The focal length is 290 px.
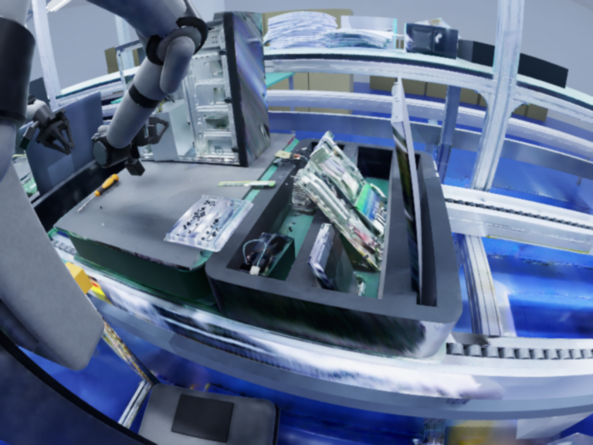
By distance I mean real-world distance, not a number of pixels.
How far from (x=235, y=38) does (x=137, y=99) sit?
274mm

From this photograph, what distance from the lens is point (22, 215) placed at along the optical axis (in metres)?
0.200

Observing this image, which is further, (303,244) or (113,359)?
(113,359)

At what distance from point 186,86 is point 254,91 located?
171 mm

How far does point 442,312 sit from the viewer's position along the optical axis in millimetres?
352

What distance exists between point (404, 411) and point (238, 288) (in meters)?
0.630

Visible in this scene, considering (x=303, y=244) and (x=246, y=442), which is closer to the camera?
(x=303, y=244)

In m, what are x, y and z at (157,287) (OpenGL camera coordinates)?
(-0.279, -0.130, -0.536)

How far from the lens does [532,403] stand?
550 millimetres

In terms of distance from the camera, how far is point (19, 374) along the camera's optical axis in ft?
0.618

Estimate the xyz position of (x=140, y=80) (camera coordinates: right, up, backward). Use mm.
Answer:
(-233, 211, -358)

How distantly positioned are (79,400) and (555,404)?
1.170 meters

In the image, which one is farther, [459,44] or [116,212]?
[459,44]

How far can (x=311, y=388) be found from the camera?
2.329ft

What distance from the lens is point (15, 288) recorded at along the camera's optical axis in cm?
18.6

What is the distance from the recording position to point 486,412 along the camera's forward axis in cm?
57.9

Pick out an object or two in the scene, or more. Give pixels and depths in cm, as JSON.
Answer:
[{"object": "clear plastic parts tray", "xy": [218, 209], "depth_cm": 53.9}, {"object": "motherboard", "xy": [362, 219], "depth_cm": 58.5}, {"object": "drive", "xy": [334, 261], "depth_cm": 44.4}, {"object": "grey side panel", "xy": [414, 205], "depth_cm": 30.9}]

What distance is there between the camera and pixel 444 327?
0.343 m
